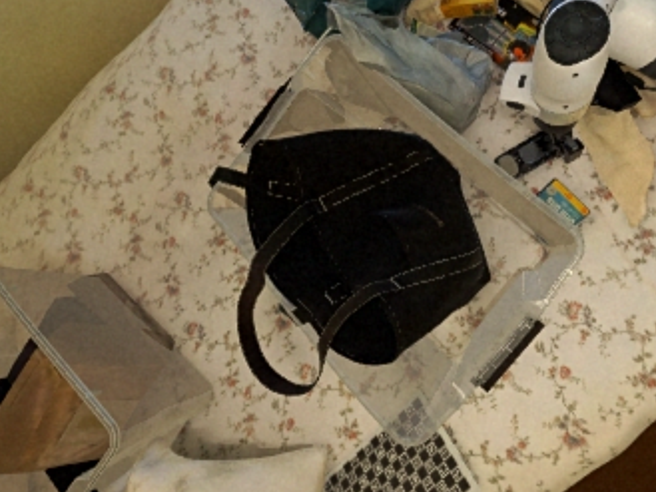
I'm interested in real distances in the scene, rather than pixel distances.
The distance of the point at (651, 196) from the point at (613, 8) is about 38.8 cm.
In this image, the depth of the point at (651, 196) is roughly 57.2 cm.
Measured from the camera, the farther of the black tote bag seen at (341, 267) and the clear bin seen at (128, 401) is the clear bin.
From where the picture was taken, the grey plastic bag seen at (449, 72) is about 63.6 cm away.
